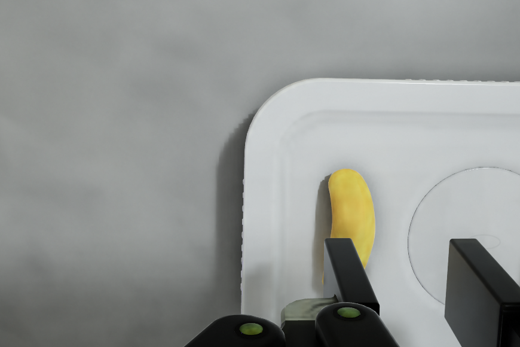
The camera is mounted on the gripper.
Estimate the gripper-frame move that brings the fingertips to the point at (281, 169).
left 2.9cm, up 1.2cm and forward 5.4cm

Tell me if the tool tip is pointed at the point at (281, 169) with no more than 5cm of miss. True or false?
true

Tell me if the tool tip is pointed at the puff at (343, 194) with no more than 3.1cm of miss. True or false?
true

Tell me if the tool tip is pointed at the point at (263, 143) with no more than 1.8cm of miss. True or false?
false

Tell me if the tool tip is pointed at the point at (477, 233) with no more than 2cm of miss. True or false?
false

